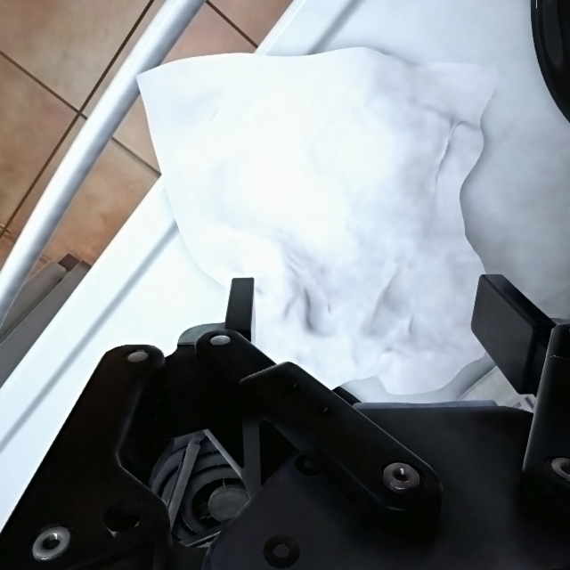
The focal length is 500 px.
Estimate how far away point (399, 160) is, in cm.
23.8
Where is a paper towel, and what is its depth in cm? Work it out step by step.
Pixel: (291, 199)
Endpoints: (172, 211), (464, 224)
Span in the image = sqrt((464 - 172)^2 + (224 - 211)^2) = 292 px
Actual span: about 14.7 cm
Distance = focal length * actual span / span in the image = 500 * 14.7 / 292 = 25.2 cm
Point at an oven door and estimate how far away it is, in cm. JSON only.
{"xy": [29, 251], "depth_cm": 34.2}
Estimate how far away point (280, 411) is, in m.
0.09
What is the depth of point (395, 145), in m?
0.23
